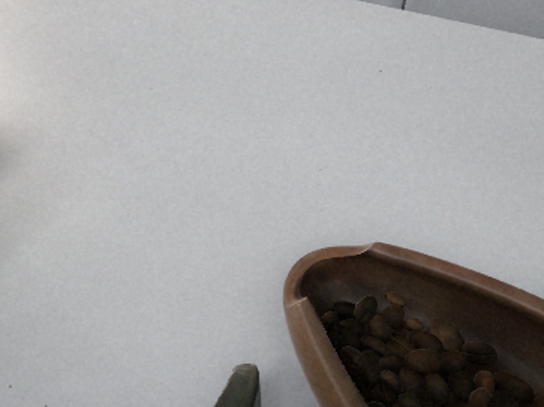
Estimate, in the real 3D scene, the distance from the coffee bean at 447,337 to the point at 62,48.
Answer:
384 millimeters
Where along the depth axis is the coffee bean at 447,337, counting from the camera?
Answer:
128 millimeters
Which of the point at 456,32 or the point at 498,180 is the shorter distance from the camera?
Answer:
The point at 498,180
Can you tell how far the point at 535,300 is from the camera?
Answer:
116 millimeters
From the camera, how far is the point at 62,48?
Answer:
362 millimeters
